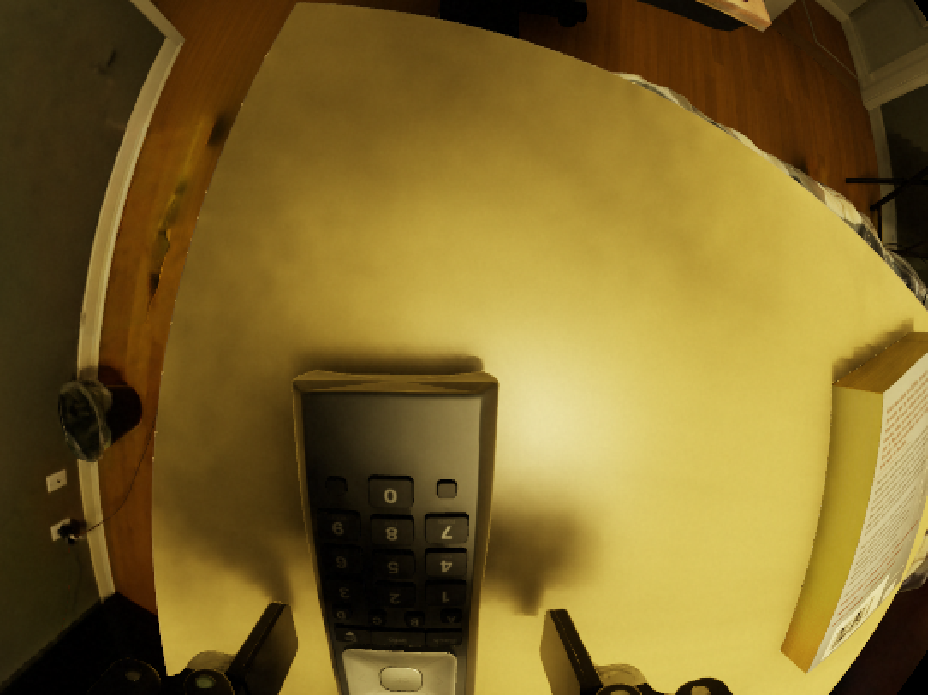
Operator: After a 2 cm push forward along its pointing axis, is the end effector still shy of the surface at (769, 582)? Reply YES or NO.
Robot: NO
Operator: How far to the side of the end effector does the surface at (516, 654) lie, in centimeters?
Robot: 3.6 cm to the right
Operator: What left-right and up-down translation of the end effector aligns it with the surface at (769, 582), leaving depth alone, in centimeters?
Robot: 16.4 cm to the right, 2.4 cm down
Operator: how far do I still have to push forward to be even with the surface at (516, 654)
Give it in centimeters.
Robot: 0.6 cm
